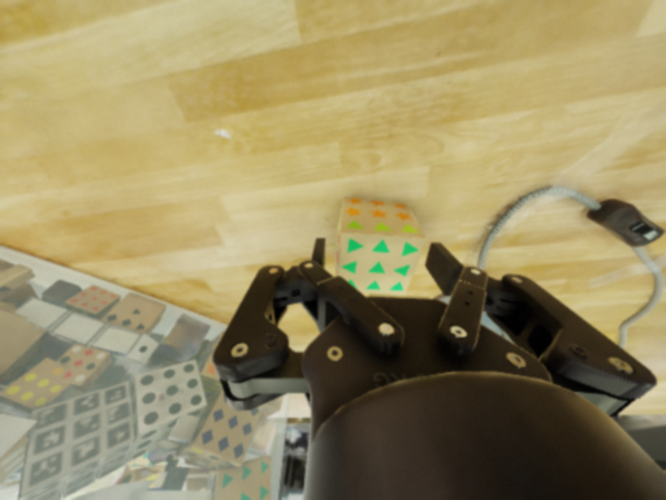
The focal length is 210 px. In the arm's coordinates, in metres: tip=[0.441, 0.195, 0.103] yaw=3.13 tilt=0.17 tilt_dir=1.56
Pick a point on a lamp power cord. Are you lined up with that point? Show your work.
Lamp power cord: pixel (533, 195)
Going straight down, the gripper lands at: (370, 229)
Gap right in the picture: about 0.125 m
Gap up in the picture: about 0.037 m
Picture right, in the arm's axes = (cos(yaw), sin(yaw)) = (cos(3.13), sin(3.13)) = (-1.000, 0.012)
Picture up, in the arm's axes = (-sin(yaw), cos(yaw)) = (-0.012, -1.000)
Move = gap right * picture right + gap up * picture up = 0.125 * (-1.000, 0.012) + 0.037 * (-0.012, -1.000) = (-0.125, -0.035) m
New position = tip + move = (0.441, 0.195) + (-0.125, -0.035) = (0.316, 0.160) m
Length of the move = sqrt((-0.125)^2 + (-0.035)^2) = 0.130 m
Lined up (within 0.02 m)? 0.130 >= 0.02, so no
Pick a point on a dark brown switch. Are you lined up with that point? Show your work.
Dark brown switch: pixel (615, 211)
Going straight down, the gripper lands at: (370, 229)
Gap right in the picture: about 0.184 m
Gap up in the picture: about 0.031 m
Picture right, in the arm's axes = (cos(yaw), sin(yaw)) = (cos(3.13), sin(3.13)) = (-1.000, 0.012)
Picture up, in the arm's axes = (-sin(yaw), cos(yaw)) = (-0.012, -1.000)
Move = gap right * picture right + gap up * picture up = 0.184 * (-1.000, 0.012) + 0.031 * (-0.012, -1.000) = (-0.184, -0.029) m
New position = tip + move = (0.441, 0.195) + (-0.184, -0.029) = (0.257, 0.166) m
Length of the move = sqrt((-0.184)^2 + (-0.029)^2) = 0.186 m
Lined up (within 0.02 m)? 0.186 >= 0.02, so no
